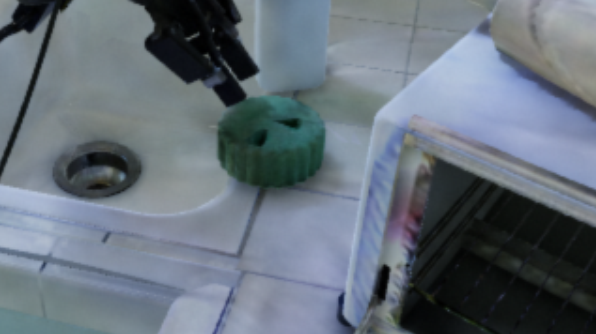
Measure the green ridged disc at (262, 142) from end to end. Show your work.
Real span ~ 9.7 cm
Edge pixels: (218, 142), (325, 142)
Apparent span = 325 - 218 = 107 px
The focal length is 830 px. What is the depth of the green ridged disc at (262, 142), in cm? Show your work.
Distance = focal length * real span / apparent span = 830 * 9.7 / 107 = 75.2 cm
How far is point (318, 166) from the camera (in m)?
0.759
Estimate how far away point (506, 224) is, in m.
0.653
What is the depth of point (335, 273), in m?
0.659
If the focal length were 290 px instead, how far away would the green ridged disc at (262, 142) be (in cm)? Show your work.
Distance = focal length * real span / apparent span = 290 * 9.7 / 107 = 26.3 cm
